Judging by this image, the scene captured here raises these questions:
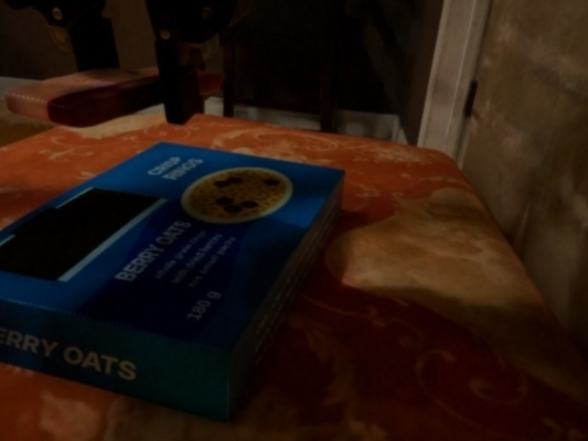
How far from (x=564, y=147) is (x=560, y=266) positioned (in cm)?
7.0

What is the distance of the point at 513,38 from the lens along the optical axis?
0.399 meters

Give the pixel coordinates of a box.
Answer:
(200,305)

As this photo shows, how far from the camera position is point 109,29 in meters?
0.229

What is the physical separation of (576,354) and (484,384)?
5.9cm

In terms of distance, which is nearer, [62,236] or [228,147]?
[62,236]

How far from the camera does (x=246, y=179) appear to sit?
0.305 m

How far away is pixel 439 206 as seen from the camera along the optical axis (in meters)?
0.368

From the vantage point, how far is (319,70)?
2.108 metres

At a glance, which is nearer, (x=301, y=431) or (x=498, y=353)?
(x=301, y=431)

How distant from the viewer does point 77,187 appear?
10.94 inches

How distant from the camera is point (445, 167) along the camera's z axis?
1.505ft

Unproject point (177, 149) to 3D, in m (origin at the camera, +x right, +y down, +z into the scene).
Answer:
(-0.080, -0.049, 0.351)

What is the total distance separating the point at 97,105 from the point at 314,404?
13.3 cm

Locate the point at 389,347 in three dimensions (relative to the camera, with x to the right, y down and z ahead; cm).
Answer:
(4.1, 5.4, 21.8)

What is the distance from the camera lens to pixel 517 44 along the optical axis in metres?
0.388

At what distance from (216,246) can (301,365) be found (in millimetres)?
64

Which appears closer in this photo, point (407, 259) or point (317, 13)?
point (407, 259)
